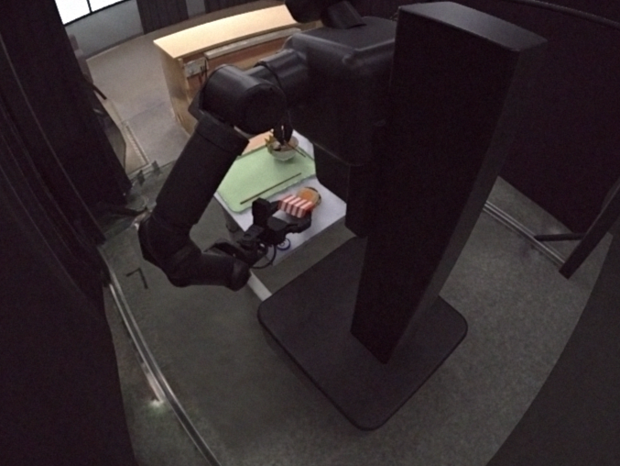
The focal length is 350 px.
**what depth is the red-and-white striped container seen at <288, 202> at
Report lengths in inches.**
41.6 inches.

**distance camera the spot at <264, 205>
Report lengths in inches.**
34.6 inches.

**depth from camera for the spot at <266, 191>
Report lengths in inches.**
46.2 inches.

**The red-and-white striped container seen at <288, 202> and the spot at <266, 191>: distance? Report lengths in inches.**
5.9 inches.

**I want to know how far the spot at <327, 273> is from the camera. Report lengths in inches.**
52.0 inches.

**How far does the camera sit from the spot at <507, 45>? Report lengths in inches.**
12.0 inches.

**How far is the spot at <341, 188> from me, looking through this camera? Report lengths in inches.**
28.0 inches.

